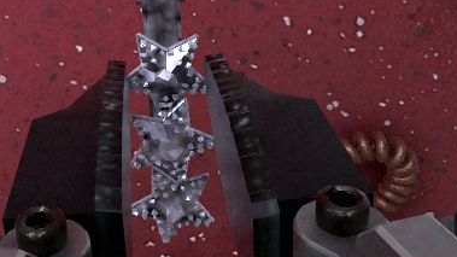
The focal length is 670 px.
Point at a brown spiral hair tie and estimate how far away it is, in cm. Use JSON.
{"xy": [392, 156], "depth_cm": 26.4}
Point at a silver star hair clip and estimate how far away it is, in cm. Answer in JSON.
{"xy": [173, 129], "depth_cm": 13.3}
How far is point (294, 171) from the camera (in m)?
0.08
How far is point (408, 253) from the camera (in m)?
0.05
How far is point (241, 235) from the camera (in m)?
0.09
